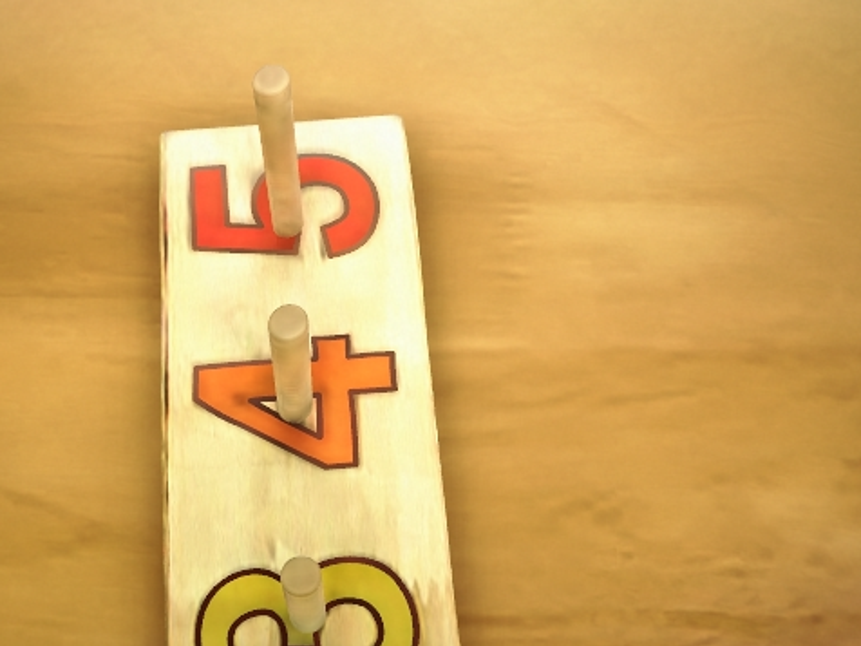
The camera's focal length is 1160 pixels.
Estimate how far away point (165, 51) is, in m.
0.283
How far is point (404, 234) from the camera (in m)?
0.248
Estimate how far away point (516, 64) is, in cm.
27.9
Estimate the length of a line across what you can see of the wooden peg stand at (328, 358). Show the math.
True span ≈ 5.5 cm
Opposite edges: (161, 363), (428, 356)
Apparent span = sqrt((428 - 161)^2 + (363 - 356)^2) = 267 px
